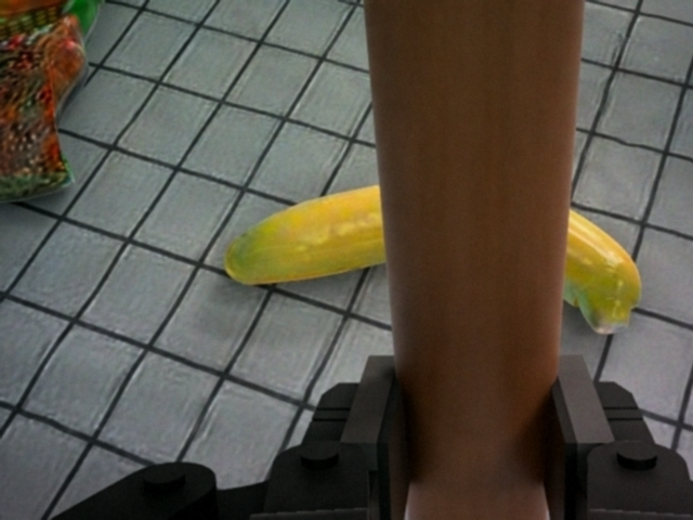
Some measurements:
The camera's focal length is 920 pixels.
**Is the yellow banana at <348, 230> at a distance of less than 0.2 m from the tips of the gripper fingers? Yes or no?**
No

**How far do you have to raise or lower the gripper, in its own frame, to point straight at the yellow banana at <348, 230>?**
0.026 m down

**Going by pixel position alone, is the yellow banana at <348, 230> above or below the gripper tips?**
Above

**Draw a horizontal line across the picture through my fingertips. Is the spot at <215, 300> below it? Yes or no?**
No

